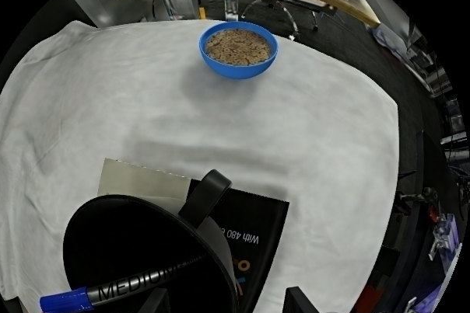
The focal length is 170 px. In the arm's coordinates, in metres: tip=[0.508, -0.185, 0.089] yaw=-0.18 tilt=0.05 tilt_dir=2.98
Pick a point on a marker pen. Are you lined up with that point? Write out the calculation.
Marker pen: at (143, 277)
Going straight down, the gripper lands at: (228, 263)
Gap right in the image ≈ -0.060 m
Gap up in the image ≈ 0.001 m
Image right, in the arm's axes = (cos(yaw), sin(yaw)) = (cos(-0.18), sin(-0.18)) = (0.984, -0.179)
Image up, in the arm's axes = (-sin(yaw), cos(yaw)) = (0.179, 0.984)
Move = gap right · image right + gap up · image up = -0.060 · (0.984, -0.179) + 0.001 · (0.179, 0.984) = (-0.059, 0.012) m
Target = tip + move = (0.508, -0.185) + (-0.059, 0.012) = (0.449, -0.173) m
Distance to move = √((-0.059)² + 0.012²) = 0.060 m
Lined up (within 0.02 m)? 0.060 ≥ 0.02, so no
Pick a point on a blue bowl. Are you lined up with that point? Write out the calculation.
Blue bowl: at (240, 57)
Going straight down, the gripper lands at: (228, 263)
Gap right in the image ≈ 0.017 m
Gap up in the image ≈ 0.225 m
Image right, in the arm's axes = (cos(yaw), sin(yaw)) = (cos(-0.18), sin(-0.18)) = (0.984, -0.179)
Image up, in the arm's axes = (-sin(yaw), cos(yaw)) = (0.179, 0.984)
Move = gap right · image right + gap up · image up = 0.017 · (0.984, -0.179) + 0.225 · (0.179, 0.984) = (0.057, 0.218) m
Target = tip + move = (0.508, -0.185) + (0.057, 0.218) = (0.565, 0.033) m
Distance to move = √(0.057² + 0.218²) = 0.225 m
Lined up (within 0.02 m)? 0.225 ≥ 0.02, so no
